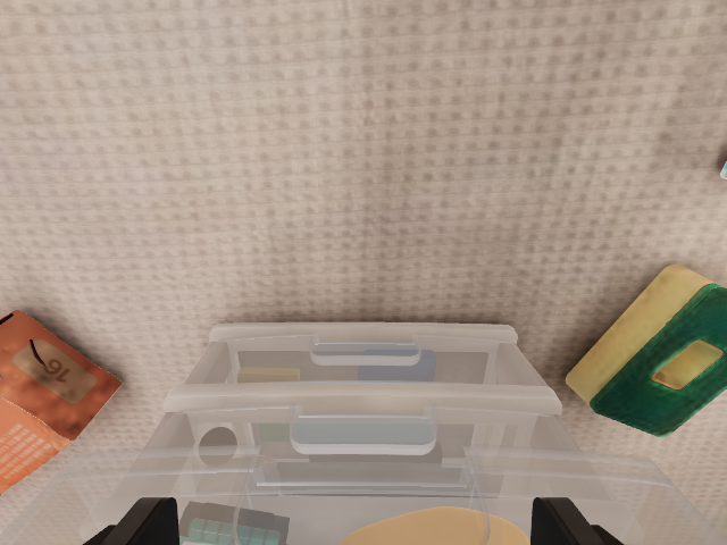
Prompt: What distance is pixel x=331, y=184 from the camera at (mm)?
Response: approximately 208 millimeters

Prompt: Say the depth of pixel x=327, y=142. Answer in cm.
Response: approximately 19.8 centimeters

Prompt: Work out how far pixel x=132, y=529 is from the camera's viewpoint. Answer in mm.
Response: approximately 73 millimeters

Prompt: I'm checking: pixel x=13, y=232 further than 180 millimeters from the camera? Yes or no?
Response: yes

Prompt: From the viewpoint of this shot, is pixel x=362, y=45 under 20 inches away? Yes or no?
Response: yes

